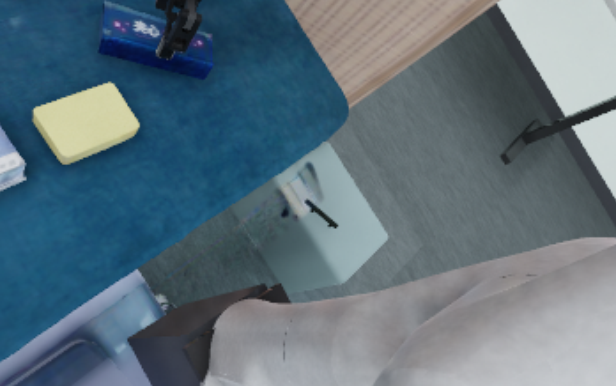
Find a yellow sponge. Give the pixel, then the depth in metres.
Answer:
[96,112], 0.448 metres

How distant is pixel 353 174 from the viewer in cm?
193.9

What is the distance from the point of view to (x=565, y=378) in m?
0.17

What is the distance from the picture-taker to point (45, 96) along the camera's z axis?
438 millimetres

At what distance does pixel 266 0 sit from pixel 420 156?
169.0 centimetres

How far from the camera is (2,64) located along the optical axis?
418 mm

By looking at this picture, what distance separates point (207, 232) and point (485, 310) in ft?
4.02

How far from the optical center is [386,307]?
0.34 m

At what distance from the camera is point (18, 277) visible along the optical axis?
35.3cm

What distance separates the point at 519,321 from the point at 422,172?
2136mm

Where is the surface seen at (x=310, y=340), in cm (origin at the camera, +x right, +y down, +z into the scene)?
(-0.2, 13.3, 34.7)

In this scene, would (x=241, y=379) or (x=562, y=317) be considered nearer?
(x=562, y=317)

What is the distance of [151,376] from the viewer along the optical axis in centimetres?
66.1

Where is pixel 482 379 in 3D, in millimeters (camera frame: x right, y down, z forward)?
(69, 80, 180)

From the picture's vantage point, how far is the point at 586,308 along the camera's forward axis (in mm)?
189

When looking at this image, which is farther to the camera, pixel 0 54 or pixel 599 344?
pixel 0 54

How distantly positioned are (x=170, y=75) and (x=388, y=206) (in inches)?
61.89
